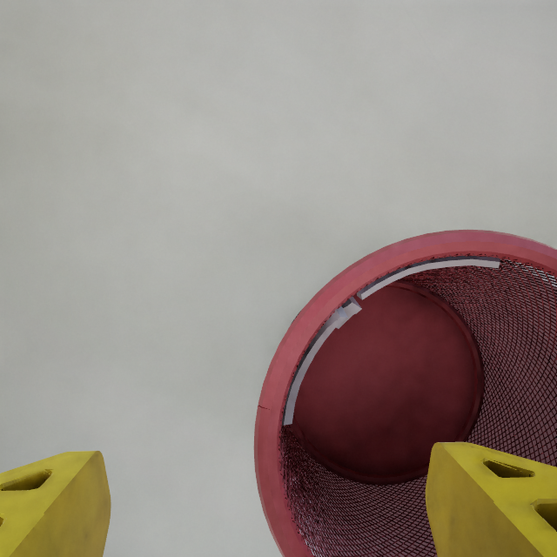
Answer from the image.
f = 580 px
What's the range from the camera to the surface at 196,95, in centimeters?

22 cm

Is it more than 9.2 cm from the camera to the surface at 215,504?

Yes

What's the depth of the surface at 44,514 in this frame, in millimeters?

69 mm

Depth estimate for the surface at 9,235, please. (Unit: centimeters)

22 cm

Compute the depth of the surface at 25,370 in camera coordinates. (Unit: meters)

0.22 m

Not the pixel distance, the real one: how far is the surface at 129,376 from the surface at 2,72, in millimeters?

125 mm

